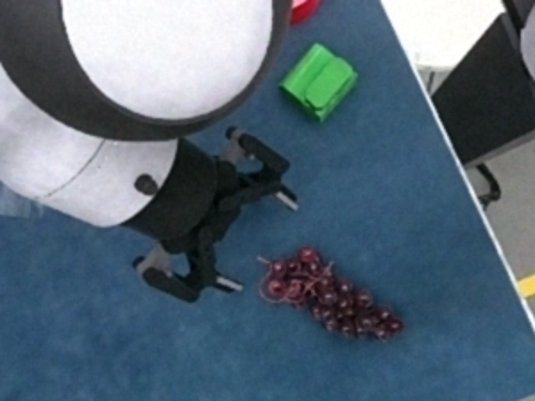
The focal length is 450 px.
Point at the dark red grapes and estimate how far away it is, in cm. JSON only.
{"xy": [326, 314], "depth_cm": 46.7}
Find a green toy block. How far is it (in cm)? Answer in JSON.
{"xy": [324, 81], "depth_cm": 47.9}
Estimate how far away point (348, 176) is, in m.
0.511
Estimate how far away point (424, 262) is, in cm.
50.2
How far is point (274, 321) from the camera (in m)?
0.498
